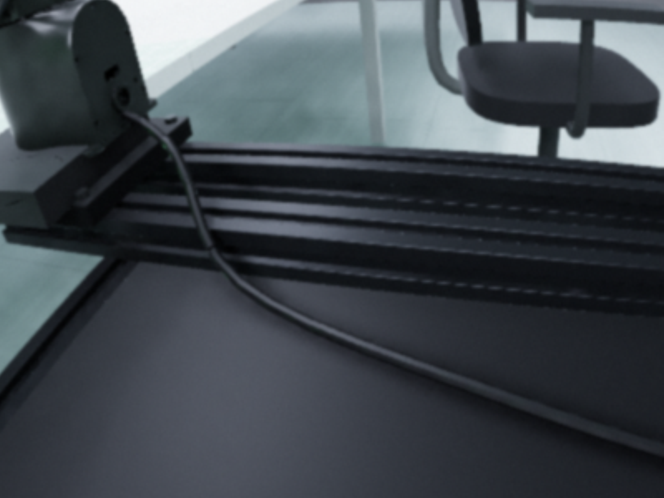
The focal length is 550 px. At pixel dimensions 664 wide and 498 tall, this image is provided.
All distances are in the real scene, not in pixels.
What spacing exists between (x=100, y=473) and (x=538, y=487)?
0.533 feet

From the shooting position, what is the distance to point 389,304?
0.841 feet

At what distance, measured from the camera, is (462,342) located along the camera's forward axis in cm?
23.1

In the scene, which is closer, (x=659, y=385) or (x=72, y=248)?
(x=659, y=385)

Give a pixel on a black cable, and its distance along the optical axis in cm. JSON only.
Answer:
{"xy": [424, 367], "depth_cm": 21.4}

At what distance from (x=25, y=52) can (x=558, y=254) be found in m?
0.30

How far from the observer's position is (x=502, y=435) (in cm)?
19.0

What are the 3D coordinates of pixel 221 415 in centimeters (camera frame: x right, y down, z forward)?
(-4.4, 6.7, 21.1)

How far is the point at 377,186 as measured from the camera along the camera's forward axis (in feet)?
1.08

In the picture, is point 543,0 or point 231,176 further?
point 543,0

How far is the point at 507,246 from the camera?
9.59 inches

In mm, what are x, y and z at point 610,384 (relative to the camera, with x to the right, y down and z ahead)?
(113, 55, 201)

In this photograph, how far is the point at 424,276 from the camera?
0.26m

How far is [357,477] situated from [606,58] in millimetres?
1373

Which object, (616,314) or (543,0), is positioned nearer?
(616,314)

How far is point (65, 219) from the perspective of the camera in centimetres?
29.6

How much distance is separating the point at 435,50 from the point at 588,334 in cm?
109.2

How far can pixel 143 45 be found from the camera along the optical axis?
60.8 centimetres
